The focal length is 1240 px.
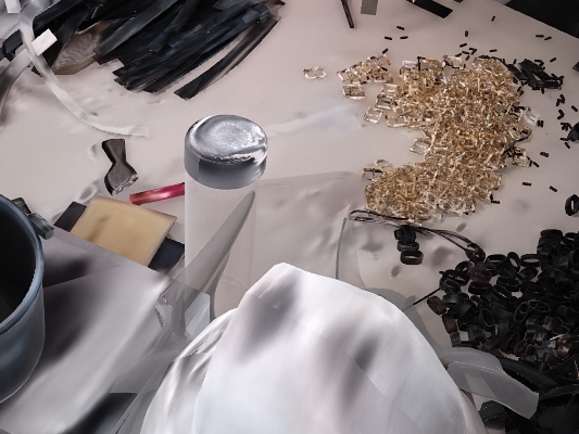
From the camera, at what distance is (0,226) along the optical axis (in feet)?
3.17

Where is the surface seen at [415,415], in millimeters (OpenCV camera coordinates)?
(78, 122, 767)

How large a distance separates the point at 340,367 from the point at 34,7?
82.2 centimetres

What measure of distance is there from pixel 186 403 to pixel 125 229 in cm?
45.0

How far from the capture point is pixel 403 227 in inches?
49.63

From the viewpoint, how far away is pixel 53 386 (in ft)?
3.16

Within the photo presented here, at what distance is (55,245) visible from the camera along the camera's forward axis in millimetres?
1051

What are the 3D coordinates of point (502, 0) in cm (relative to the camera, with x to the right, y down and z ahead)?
(39.0, -39.8, 228.4)

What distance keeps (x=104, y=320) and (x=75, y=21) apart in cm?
54.8

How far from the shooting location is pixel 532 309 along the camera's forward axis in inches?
46.49

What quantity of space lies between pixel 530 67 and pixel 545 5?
80.1 cm

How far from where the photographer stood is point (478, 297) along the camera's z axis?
1.21 m

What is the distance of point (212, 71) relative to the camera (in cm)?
145.4

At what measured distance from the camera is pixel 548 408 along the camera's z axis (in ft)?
3.48

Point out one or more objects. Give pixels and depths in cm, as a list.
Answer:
- plain strap [212, 52]: 148.0 cm

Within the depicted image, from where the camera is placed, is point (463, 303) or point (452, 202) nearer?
point (463, 303)

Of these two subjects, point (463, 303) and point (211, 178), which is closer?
point (211, 178)

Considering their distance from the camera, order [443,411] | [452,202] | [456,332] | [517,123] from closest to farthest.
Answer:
[443,411], [456,332], [452,202], [517,123]
